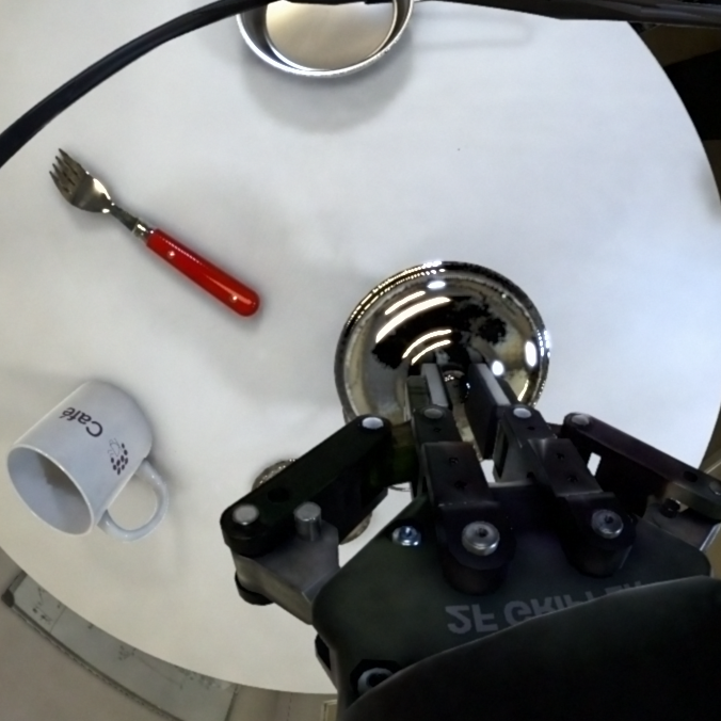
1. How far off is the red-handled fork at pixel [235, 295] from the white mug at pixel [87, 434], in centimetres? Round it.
roughly 14 cm
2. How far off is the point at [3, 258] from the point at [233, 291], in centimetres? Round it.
roughly 22 cm
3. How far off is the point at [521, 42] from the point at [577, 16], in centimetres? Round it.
roughly 18 cm
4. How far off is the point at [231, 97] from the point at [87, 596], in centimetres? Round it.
roughly 62 cm
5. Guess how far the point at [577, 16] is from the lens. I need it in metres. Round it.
The camera is 0.06 m from the point at [577, 16].
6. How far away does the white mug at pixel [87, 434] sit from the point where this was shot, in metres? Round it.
0.25 m, roughly.
